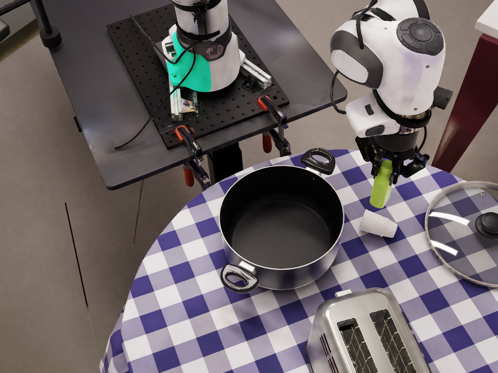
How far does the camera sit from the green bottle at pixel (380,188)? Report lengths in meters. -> Around 1.21m.
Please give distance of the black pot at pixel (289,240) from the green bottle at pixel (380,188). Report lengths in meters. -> Around 0.24m, point to point.
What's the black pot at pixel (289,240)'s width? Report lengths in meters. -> Probably around 0.25m.
